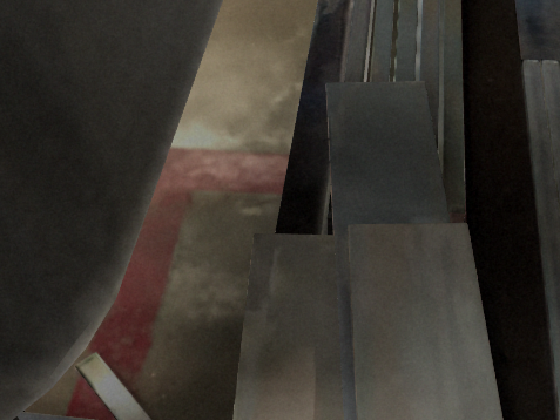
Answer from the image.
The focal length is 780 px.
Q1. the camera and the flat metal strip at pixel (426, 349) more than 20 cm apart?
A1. Yes.

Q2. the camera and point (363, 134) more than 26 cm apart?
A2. Yes.

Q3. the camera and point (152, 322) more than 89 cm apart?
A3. Yes.

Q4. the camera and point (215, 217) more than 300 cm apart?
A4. No.

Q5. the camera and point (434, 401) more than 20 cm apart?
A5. Yes.

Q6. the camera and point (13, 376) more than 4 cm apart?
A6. Yes.

